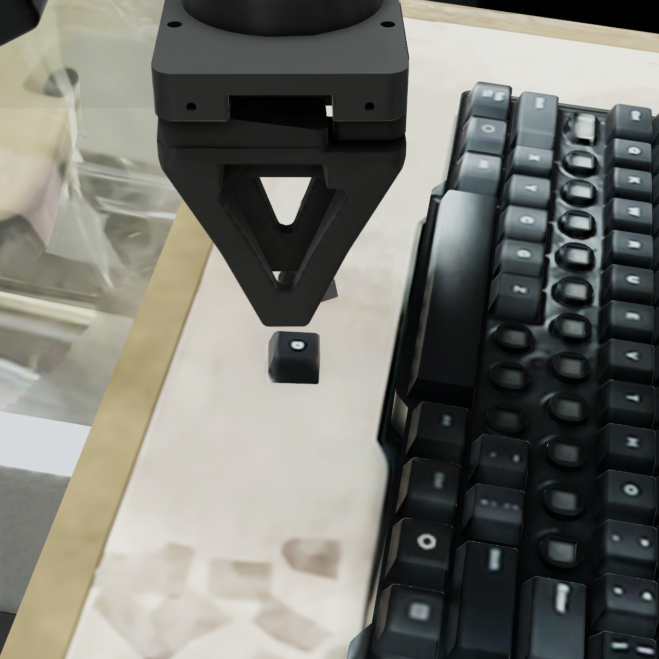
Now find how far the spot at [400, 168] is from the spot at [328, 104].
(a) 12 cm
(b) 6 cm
(b) 6 cm
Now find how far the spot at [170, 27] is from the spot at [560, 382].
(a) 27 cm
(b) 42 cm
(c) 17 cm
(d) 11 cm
(c) 17 cm
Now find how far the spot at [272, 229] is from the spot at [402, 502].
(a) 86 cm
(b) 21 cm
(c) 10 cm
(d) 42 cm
(c) 10 cm
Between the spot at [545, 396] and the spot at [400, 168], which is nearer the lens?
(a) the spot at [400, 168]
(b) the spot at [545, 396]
(a) the spot at [400, 168]
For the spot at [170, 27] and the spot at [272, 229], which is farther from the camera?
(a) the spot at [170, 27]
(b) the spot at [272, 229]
(b) the spot at [272, 229]
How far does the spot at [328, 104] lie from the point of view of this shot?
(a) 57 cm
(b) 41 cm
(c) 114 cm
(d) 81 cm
(b) 41 cm
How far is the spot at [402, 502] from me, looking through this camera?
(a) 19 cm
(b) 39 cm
(b) 39 cm
